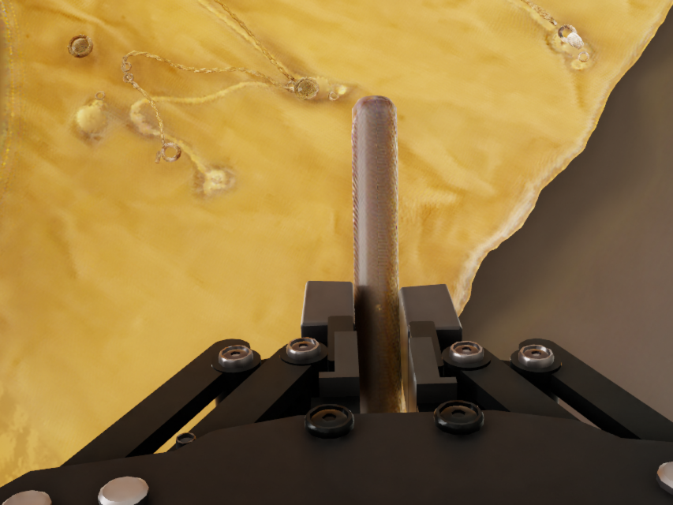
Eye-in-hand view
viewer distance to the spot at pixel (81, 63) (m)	0.23
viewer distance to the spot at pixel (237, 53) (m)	0.23
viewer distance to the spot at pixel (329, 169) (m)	0.22
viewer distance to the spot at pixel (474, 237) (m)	0.21
